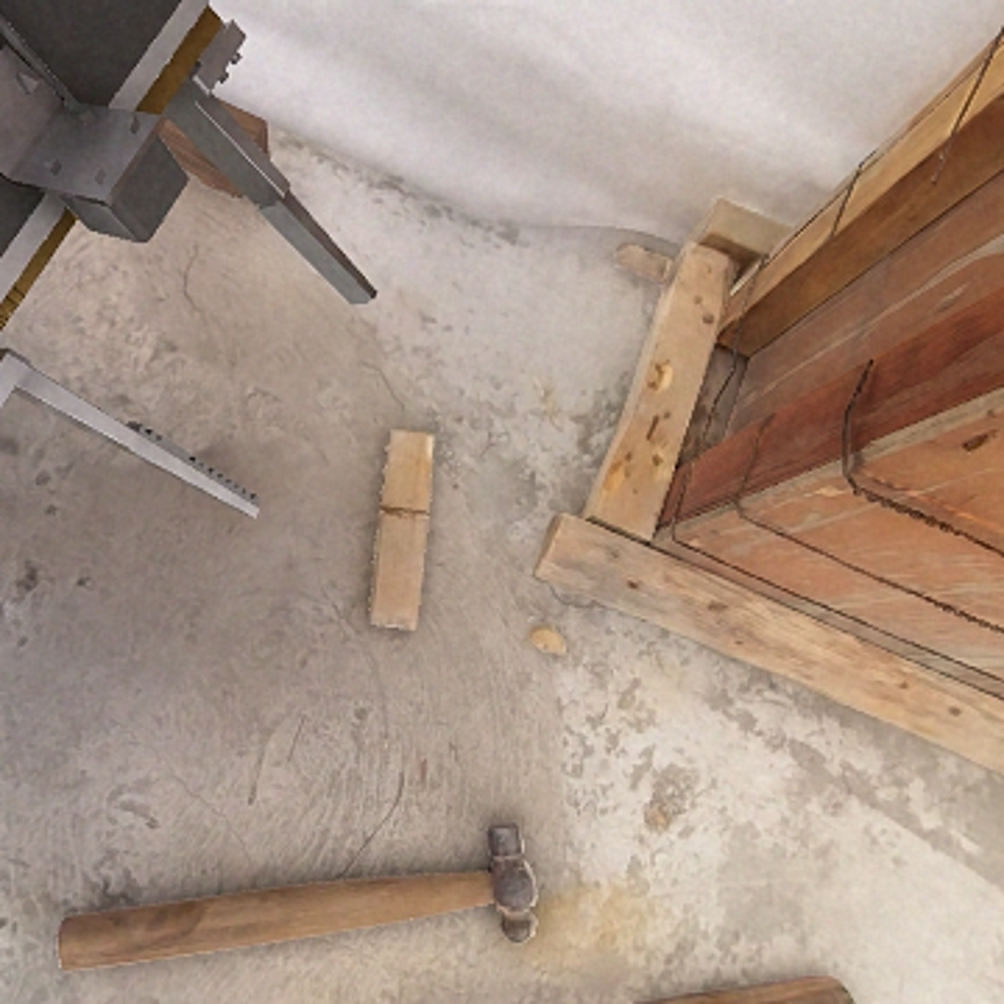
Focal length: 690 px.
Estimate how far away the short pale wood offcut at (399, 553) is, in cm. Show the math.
Actual size ≈ 15.9 cm
Opposite edges: (391, 627), (413, 432)
Size in the image = √((413 - 391)² + (627 - 432)²) = 196 px
Distance from the camera = focal length · actual size / size in the image = 690 · 15.9 / 196 = 56.0 cm
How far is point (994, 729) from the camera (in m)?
0.56
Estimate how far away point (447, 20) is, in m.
0.59
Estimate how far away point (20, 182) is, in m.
0.18
